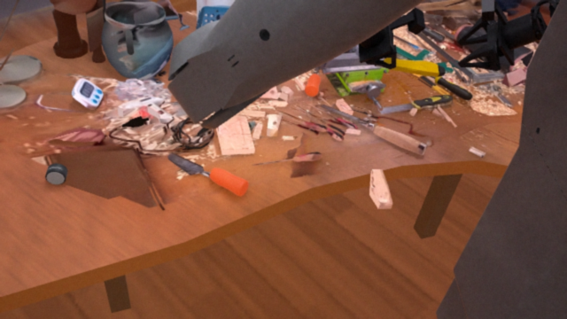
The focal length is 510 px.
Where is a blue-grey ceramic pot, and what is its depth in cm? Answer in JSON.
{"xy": [135, 38], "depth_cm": 116.1}
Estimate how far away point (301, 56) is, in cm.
46.2
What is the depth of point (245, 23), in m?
0.463
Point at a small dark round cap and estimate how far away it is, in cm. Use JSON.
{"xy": [58, 173], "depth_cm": 94.7}
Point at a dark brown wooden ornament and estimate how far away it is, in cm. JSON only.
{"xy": [72, 49], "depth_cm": 128.5}
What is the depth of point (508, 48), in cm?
101.4
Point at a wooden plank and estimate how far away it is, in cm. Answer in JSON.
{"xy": [236, 135], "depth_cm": 110.3}
